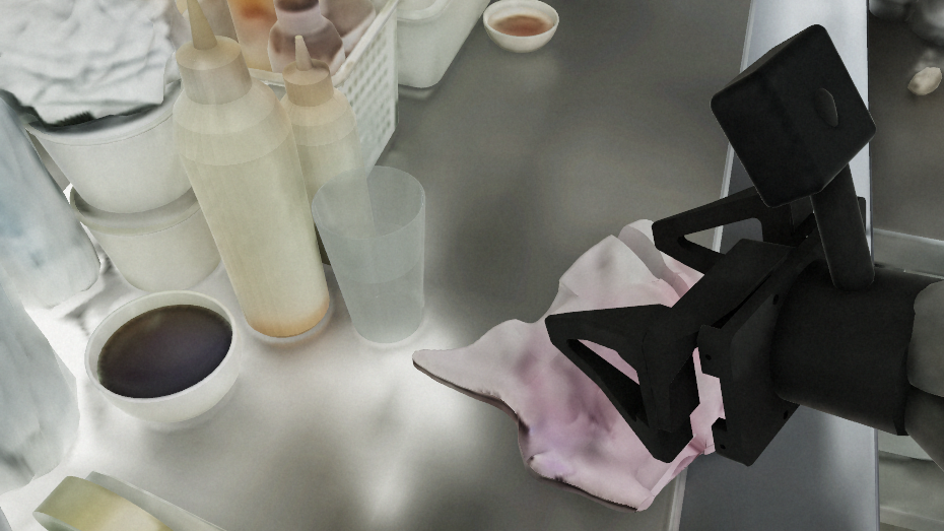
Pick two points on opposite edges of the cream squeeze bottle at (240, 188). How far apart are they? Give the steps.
Physical span ~ 7.5 cm
Endpoints: (200, 205), (300, 165)
Apparent span = sqrt((300 - 200)**2 + (205 - 165)**2) = 108 px
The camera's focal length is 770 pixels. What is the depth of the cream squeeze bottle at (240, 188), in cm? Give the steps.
Distance = focal length * physical span / apparent span = 770 * 7.5 / 108 = 53.5 cm
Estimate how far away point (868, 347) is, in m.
0.259
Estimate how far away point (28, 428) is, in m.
0.511
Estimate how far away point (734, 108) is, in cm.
23.7
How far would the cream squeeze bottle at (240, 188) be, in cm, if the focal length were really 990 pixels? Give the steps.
Distance = focal length * physical span / apparent span = 990 * 7.5 / 108 = 68.8 cm
